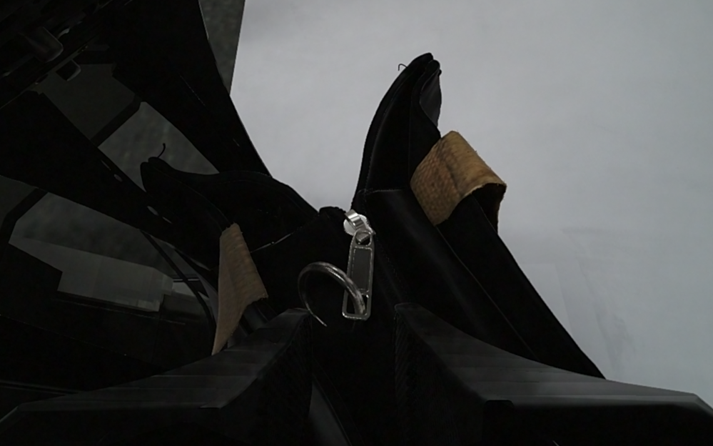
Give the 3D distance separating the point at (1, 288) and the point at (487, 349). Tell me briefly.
I get 715 mm.
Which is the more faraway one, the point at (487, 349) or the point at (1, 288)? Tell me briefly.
The point at (1, 288), by depth.
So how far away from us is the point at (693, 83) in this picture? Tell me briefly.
Maybe 400 mm.
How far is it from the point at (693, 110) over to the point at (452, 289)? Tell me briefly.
About 402 mm, straight-line.
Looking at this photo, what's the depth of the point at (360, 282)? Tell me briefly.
Somewhere near 120 mm.
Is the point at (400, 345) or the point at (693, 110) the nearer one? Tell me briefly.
The point at (400, 345), by the look of it.
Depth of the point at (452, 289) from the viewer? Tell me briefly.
I'd say 128 mm.
